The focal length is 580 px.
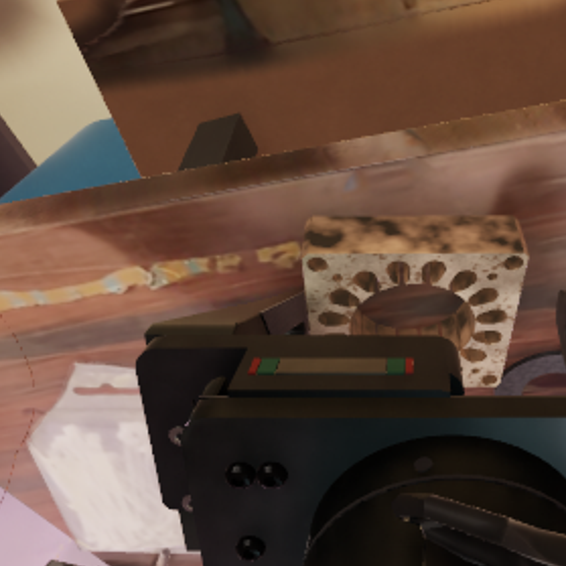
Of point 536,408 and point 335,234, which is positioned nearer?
point 536,408

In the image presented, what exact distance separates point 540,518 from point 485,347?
0.121 m

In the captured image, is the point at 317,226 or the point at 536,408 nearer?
the point at 536,408

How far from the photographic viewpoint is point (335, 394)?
0.376ft

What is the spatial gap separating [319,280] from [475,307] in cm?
5.5

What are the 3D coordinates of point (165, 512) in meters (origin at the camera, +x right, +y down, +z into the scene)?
(-0.058, 0.120, 0.344)

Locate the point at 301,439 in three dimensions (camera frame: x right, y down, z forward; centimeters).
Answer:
(0.4, 2.9, 11.3)

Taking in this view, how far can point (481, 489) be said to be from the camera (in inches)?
3.72

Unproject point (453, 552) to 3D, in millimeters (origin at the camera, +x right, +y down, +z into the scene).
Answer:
(24, 37, 80)

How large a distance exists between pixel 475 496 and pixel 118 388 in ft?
0.677

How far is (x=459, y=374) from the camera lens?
0.386 ft

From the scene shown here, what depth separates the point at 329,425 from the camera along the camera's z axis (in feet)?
0.363

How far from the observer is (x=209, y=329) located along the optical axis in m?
0.140

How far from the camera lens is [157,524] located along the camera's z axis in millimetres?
356

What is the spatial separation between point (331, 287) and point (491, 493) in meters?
0.106

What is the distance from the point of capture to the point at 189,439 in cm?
11.8

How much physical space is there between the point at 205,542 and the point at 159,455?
0.027m

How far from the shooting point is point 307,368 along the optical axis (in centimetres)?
12.1

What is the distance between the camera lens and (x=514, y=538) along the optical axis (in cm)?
6.9

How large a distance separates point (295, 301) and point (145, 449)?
0.147 metres
